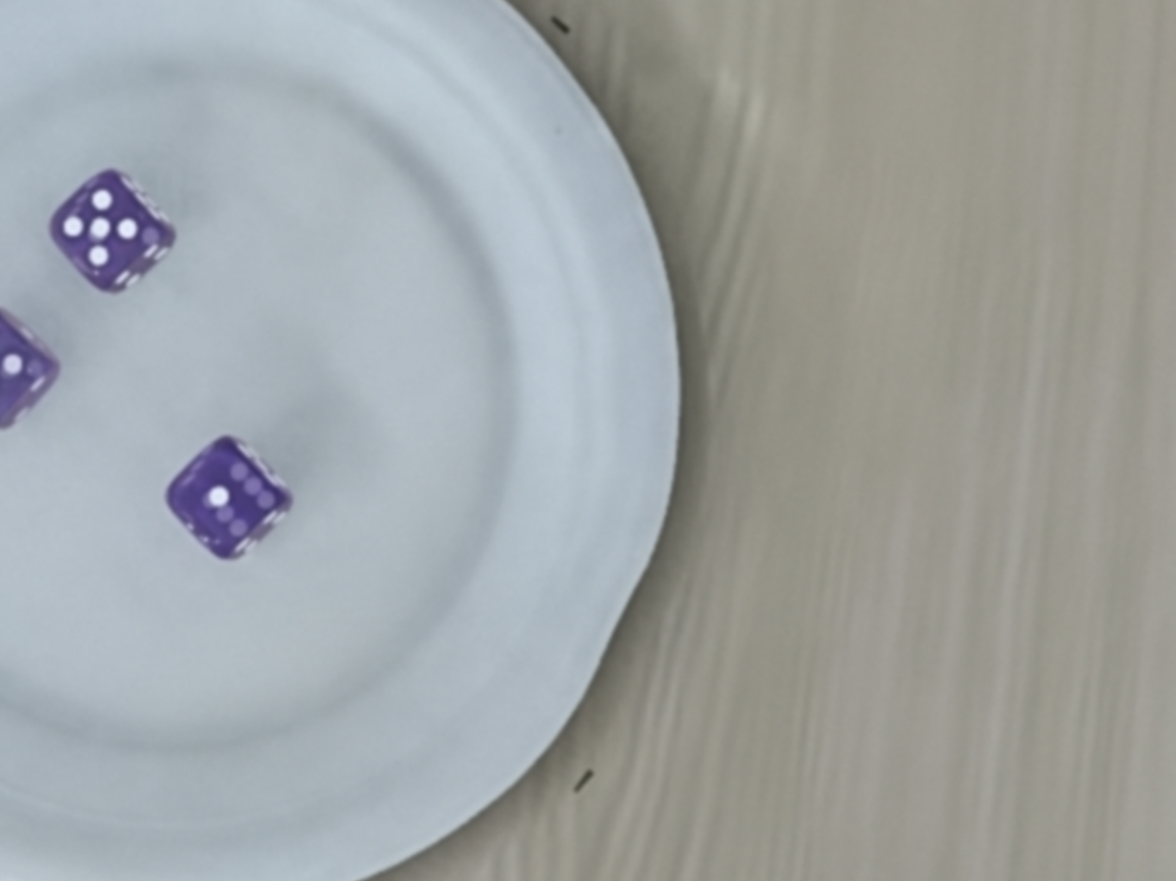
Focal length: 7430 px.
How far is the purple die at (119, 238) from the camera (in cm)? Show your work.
Actual size ≈ 1.7 cm
Edges: (73, 192), (149, 269)
Size in the image = √((149 - 73)² + (269 - 192)²) = 108 px
Depth = focal length · actual size / size in the image = 7430 · 1.7 / 108 = 117.0 cm
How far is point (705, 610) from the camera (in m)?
1.105
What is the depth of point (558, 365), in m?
1.103
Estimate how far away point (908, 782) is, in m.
1.097
